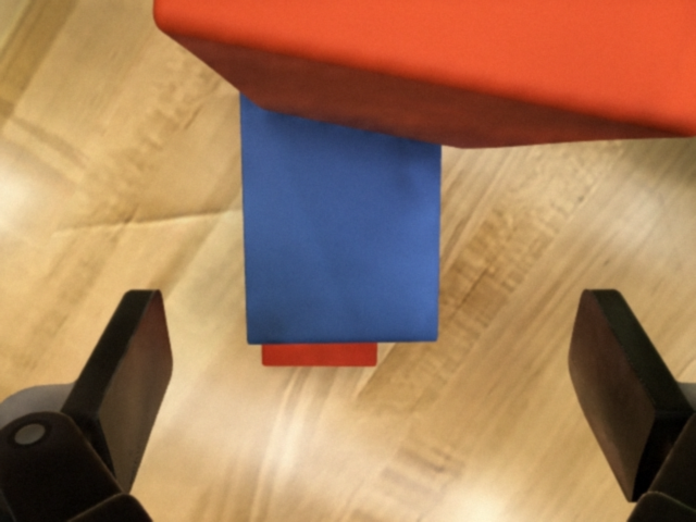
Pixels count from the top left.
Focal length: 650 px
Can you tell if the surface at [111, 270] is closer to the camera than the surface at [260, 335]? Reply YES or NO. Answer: NO
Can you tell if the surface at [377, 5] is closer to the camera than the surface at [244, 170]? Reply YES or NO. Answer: YES
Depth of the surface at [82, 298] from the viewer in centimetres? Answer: approx. 23.8 cm
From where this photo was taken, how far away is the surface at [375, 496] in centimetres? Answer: approx. 25.5 cm
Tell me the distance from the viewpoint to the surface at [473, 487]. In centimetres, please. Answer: approx. 25.5 cm
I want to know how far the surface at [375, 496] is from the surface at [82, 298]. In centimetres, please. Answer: approx. 13.5 cm
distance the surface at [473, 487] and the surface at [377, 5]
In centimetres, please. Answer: approx. 24.3 cm
